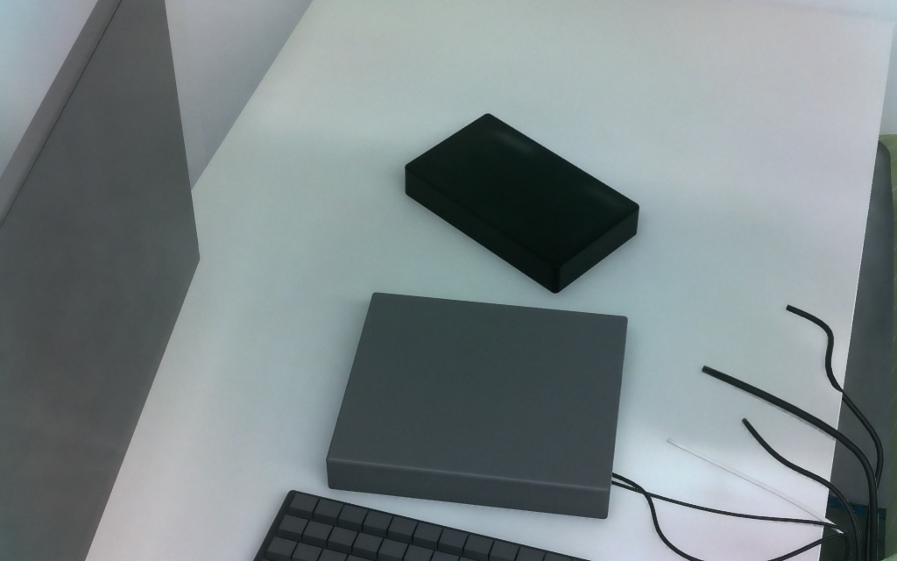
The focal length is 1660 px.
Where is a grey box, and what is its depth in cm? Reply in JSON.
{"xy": [443, 423], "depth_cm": 124.8}
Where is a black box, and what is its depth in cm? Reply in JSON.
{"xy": [481, 184], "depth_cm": 147.2}
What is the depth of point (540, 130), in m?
1.59
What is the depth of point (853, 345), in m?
2.02
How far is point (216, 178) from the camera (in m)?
1.53
